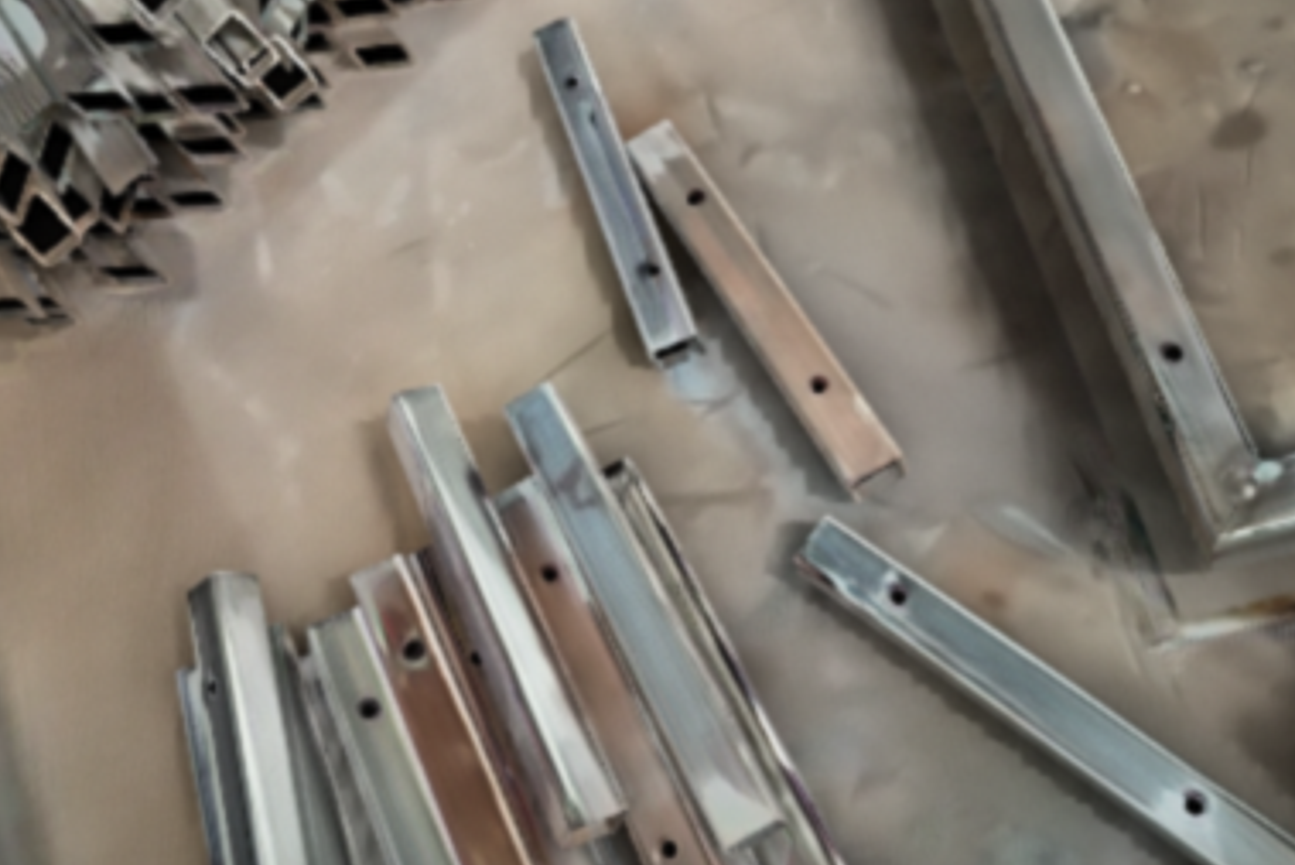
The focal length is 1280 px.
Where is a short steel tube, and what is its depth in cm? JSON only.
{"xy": [838, 422], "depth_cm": 33.3}
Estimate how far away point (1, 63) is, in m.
0.403
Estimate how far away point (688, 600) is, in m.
0.326
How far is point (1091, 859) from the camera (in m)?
0.289
